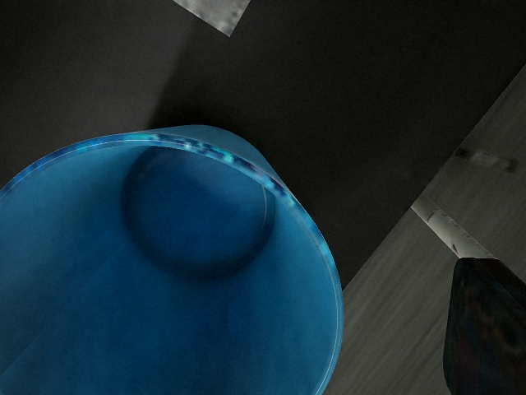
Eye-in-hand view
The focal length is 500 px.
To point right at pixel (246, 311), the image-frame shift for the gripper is down.
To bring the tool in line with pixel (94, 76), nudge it left.
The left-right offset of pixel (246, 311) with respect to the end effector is 9 millimetres right.
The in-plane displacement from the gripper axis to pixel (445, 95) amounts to 76 millimetres right and 25 millimetres up.
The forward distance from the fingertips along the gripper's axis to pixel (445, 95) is 89 millimetres.
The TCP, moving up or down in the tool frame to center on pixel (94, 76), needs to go 31 millimetres up.
